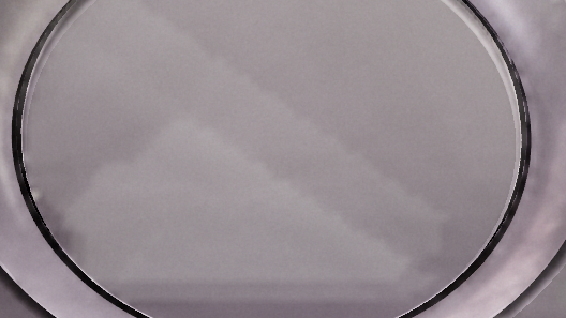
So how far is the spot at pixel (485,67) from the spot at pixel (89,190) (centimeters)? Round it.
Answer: About 3 cm
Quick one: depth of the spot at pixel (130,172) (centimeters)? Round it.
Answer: About 6 cm
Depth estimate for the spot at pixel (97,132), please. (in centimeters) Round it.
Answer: About 6 cm
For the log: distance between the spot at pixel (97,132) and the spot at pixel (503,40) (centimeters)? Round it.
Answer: About 3 cm
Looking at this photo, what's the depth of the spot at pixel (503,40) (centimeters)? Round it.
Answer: About 6 cm
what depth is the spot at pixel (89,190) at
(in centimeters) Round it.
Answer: About 7 cm
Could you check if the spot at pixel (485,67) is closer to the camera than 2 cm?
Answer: No
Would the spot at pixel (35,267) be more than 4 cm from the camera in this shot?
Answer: Yes
